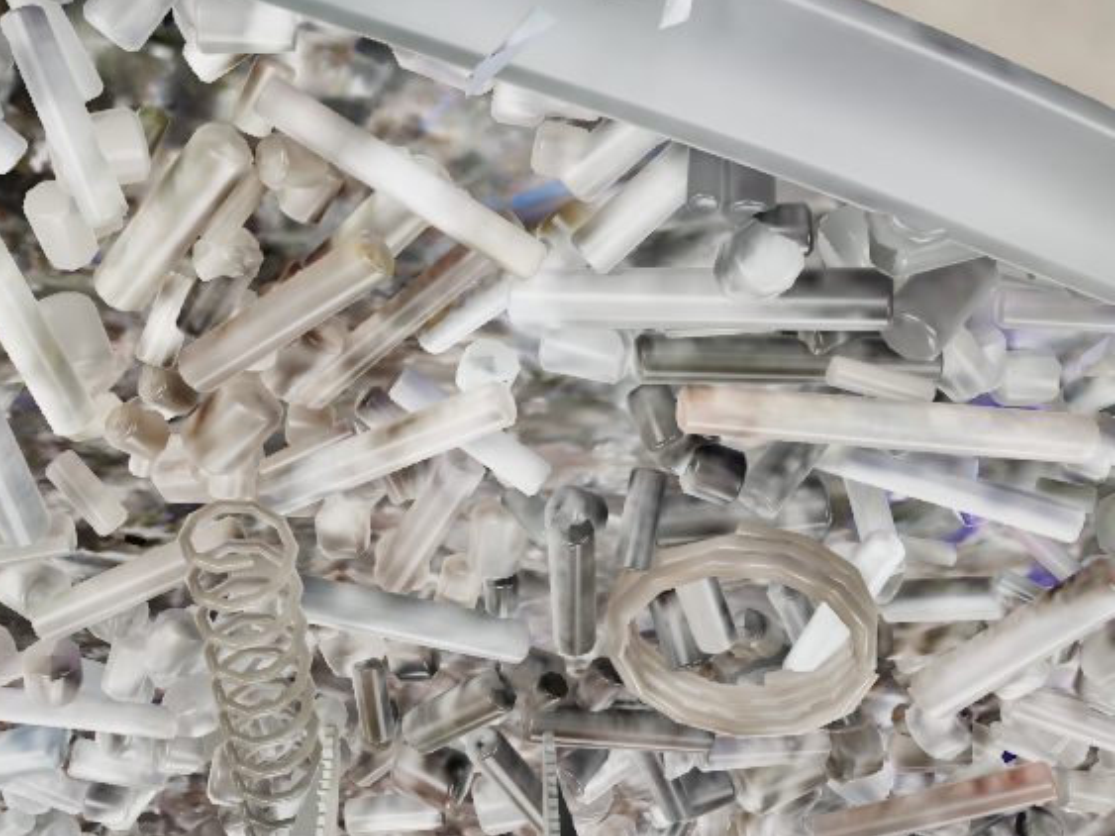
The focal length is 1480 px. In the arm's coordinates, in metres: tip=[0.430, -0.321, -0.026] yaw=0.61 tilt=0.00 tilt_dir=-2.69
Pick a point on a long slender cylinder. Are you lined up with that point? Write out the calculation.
Long slender cylinder: at (753, 417)
Going straight down, the gripper lands at: (447, 505)
Offset right in the image ≈ 0.025 m
Offset up in the image ≈ 0.017 m
Image right, in the arm's axes = (cos(yaw), sin(yaw)) = (cos(0.61), sin(0.61)) = (0.820, 0.573)
Image up, in the arm's axes = (-sin(yaw), cos(yaw)) = (-0.573, 0.820)
Move = offset right × image right + offset up × image up = 0.025 × (0.820, 0.573) + 0.017 × (-0.573, 0.820) = (0.011, 0.028) m
New position = tip + move = (0.430, -0.321) + (0.011, 0.028) = (0.441, -0.293) m
Length of the move = √(0.011² + 0.028²) = 0.030 m
Lined up (within 0.02 m)? 0.030 ≥ 0.02, so no
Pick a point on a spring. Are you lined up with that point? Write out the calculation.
Spring: at (234, 708)
Going straight down, the gripper lands at: (447, 505)
Offset right in the image ≈ -0.019 m
Offset up in the image ≈ -0.012 m
Image right, in the arm's axes = (cos(yaw), sin(yaw)) = (cos(0.61), sin(0.61)) = (0.820, 0.573)
Image up, in the arm's axes = (-sin(yaw), cos(yaw)) = (-0.573, 0.820)
Move = offset right × image right + offset up × image up = -0.019 × (0.820, 0.573) + (-0.012) × (-0.573, 0.820) = (-0.009, -0.021) m
New position = tip + move = (0.430, -0.321) + (-0.009, -0.021) = (0.421, -0.342) m
Length of the move = √((-0.009)² + (-0.021)²) = 0.023 m
Lined up (within 0.02 m)? 0.023 ≥ 0.02, so no
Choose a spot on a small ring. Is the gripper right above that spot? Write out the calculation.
Small ring: at (763, 553)
Going straight down, the gripper lands at: (447, 505)
Offset right in the image ≈ 0.028 m
Offset up in the image ≈ 0.001 m
Image right, in the arm's axes = (cos(yaw), sin(yaw)) = (cos(0.61), sin(0.61)) = (0.820, 0.573)
Image up, in the arm's axes = (-sin(yaw), cos(yaw)) = (-0.573, 0.820)
Move = offset right × image right + offset up × image up = 0.028 × (0.820, 0.573) + 0.001 × (-0.573, 0.820) = (0.022, 0.017) m
New position = tip + move = (0.430, -0.321) + (0.022, 0.017) = (0.452, -0.304) m
Length of the move = √(0.022² + 0.017²) = 0.028 m
Lined up (within 0.02 m)? 0.028 ≥ 0.02, so no
